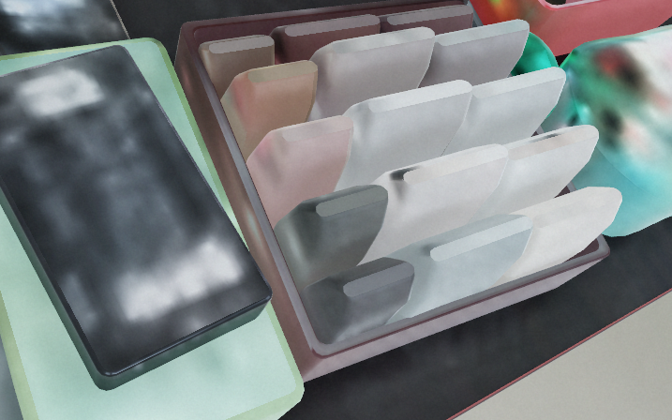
the camera and the black flat case at (112, 260) more than 0.5 m apart?
A) No B) Yes
Answer:
A
What is the direct line distance between the black flat case at (112, 260) and the surface at (275, 184)?
A) 0.11 m B) 0.06 m C) 0.02 m D) 0.04 m
Answer:
B
What depth does the camera see the surface at (275, 184) at?
A) 0.88 m B) 0.46 m C) 0.24 m D) 1.66 m
Answer:
C
What is the direct line distance between the surface at (477, 227) and the surface at (16, 10)?
A) 0.12 m B) 0.30 m C) 0.46 m D) 0.19 m
Answer:
D
Assess if the surface at (259, 262) is at a larger distance from the camera than the surface at (185, 315).
A) Yes B) No
Answer:
A
